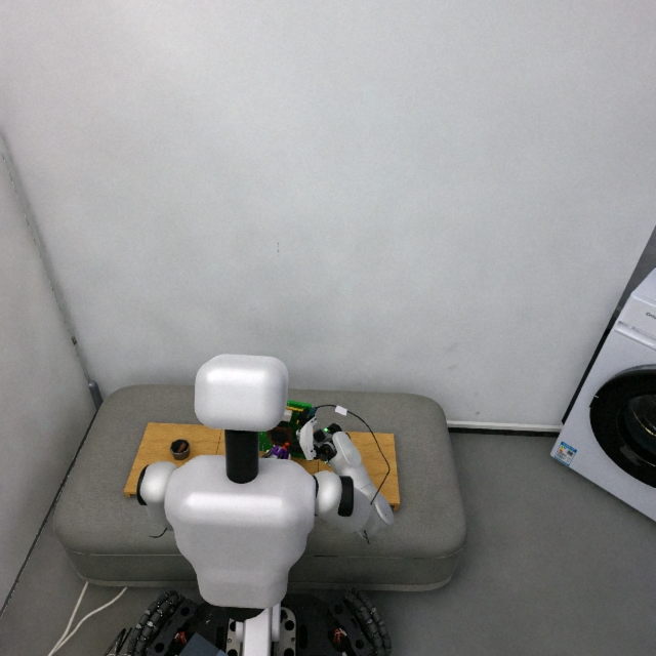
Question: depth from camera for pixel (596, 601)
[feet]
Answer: 6 ft

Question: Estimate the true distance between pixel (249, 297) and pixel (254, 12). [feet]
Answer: 3 ft

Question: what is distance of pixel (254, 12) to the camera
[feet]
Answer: 4 ft

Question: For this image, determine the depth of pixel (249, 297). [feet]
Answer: 6 ft

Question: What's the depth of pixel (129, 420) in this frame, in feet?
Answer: 6 ft

